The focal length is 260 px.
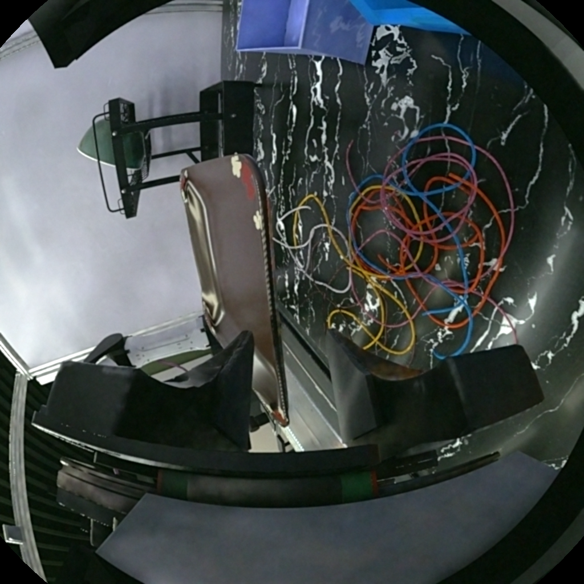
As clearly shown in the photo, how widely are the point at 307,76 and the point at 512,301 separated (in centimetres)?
33.0

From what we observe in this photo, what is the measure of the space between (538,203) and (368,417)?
0.175 m

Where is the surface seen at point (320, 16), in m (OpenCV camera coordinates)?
(0.023, -0.224, 0.127)

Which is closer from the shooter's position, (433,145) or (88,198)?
(433,145)

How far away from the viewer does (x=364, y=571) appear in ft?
0.040

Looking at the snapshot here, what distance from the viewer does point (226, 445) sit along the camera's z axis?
0.085 meters

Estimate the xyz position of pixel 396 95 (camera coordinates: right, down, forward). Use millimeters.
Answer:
(92, -174, 173)

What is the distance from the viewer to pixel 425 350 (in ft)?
0.804

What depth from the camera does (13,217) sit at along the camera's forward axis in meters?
0.395

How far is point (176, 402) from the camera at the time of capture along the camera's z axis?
0.050 m

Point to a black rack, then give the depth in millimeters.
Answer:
(239, 133), 364 millimeters

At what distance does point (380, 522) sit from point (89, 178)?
78.1 centimetres

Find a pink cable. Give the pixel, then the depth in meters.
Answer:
(472, 196), 0.147 meters

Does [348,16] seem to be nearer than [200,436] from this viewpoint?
No

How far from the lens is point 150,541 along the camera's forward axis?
0.047 ft

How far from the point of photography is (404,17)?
0.277ft

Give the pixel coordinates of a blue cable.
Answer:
[420,133]

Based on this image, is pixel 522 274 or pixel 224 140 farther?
pixel 224 140

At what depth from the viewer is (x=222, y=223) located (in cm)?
20.1

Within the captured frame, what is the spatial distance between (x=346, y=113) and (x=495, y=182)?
0.171 m
